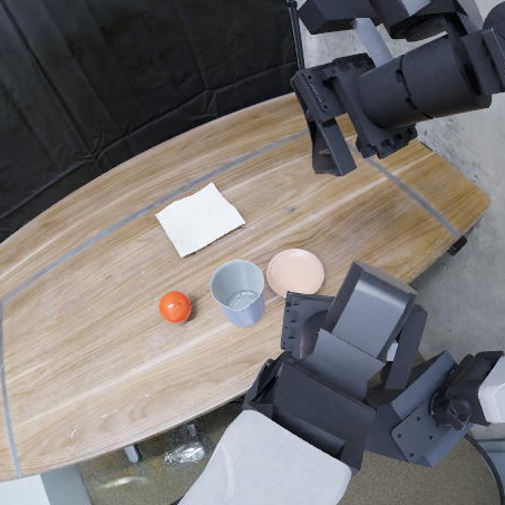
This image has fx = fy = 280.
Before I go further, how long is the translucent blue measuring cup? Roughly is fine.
It's about 11 cm long.
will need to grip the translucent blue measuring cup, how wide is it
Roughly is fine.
It measures about 7 cm.
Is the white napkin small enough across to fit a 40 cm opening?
yes
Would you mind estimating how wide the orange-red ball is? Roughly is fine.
I'd say 5 cm.
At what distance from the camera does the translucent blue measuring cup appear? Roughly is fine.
It's about 45 cm away.
